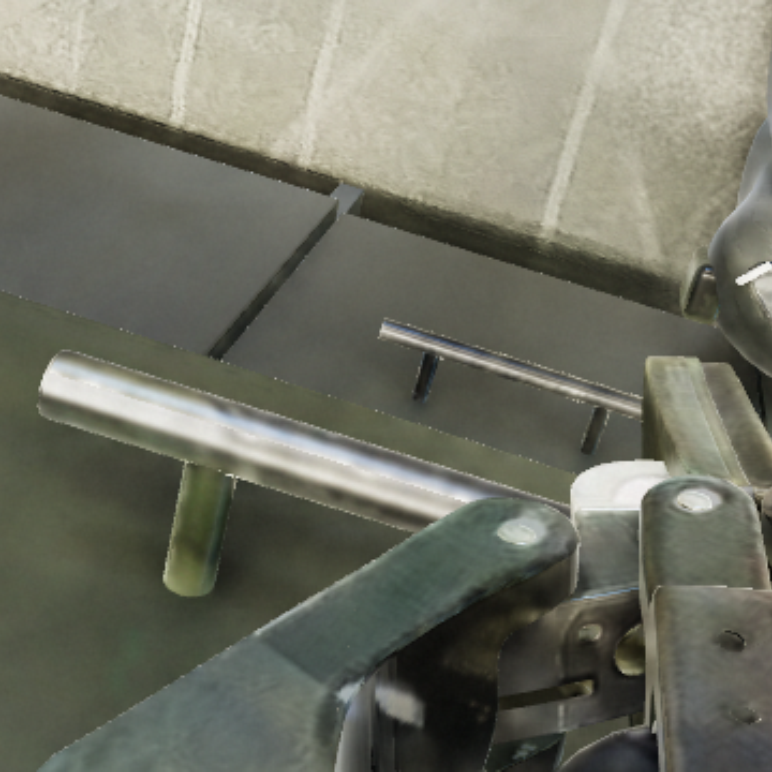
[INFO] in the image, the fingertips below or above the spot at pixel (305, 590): above
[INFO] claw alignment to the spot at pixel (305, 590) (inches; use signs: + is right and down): -2.3, 2.0
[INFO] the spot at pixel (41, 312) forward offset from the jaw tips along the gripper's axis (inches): 4.8
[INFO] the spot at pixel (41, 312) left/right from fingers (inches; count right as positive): -5.0
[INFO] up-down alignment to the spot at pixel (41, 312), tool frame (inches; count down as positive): 1.1
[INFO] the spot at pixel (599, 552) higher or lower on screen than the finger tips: lower
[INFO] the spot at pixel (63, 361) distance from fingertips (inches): 4.0
